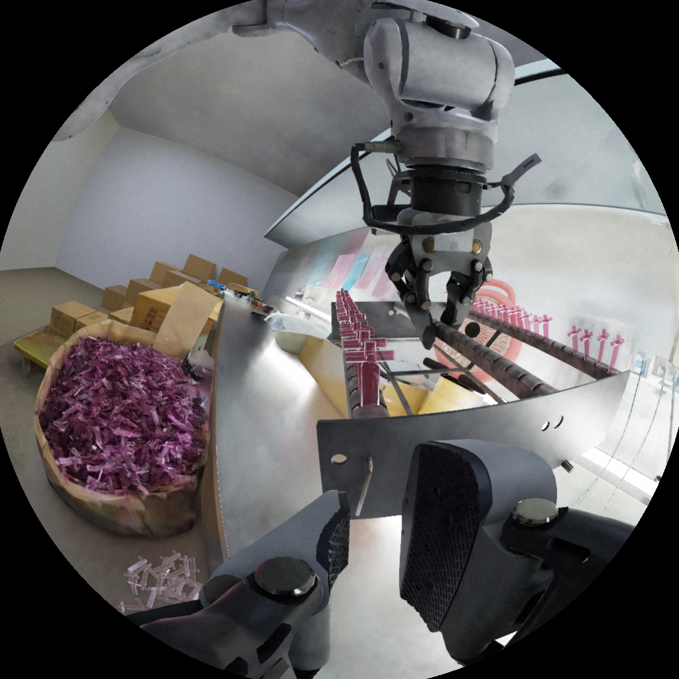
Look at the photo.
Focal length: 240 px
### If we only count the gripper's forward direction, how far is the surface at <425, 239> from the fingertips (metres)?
0.072 metres.

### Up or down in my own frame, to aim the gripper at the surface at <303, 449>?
Down.

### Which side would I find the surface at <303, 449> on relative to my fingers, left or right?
Left.

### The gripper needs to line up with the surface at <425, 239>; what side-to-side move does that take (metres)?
Right by 0.051 metres.

